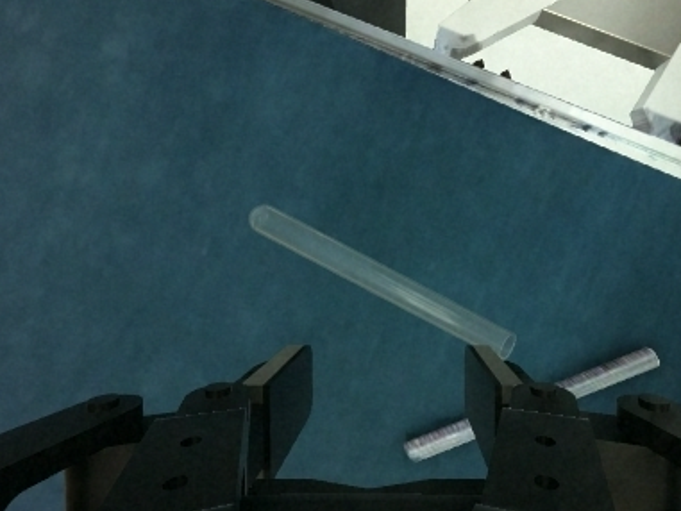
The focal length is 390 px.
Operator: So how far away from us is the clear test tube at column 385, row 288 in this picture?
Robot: Around 256 millimetres.
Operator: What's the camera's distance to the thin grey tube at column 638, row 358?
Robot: 236 millimetres, roughly.
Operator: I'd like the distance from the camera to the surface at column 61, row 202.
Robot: It's about 316 millimetres away.
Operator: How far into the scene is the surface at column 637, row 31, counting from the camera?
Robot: Close to 277 millimetres.
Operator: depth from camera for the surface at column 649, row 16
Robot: Its depth is about 275 millimetres.
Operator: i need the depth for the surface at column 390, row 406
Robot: About 279 millimetres.
